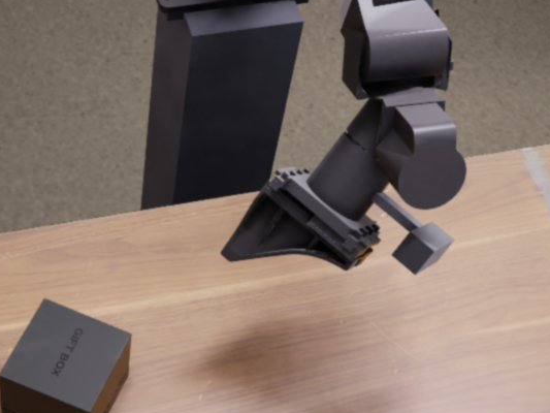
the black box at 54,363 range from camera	111 cm.
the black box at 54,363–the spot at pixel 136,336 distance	13 cm.
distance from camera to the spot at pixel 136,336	123 cm.
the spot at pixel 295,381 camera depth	122 cm.
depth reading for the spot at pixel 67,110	251 cm.
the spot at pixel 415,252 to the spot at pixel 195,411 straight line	30 cm.
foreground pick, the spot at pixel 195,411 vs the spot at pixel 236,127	The spot at pixel 195,411.
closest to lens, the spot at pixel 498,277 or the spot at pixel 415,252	The spot at pixel 415,252.
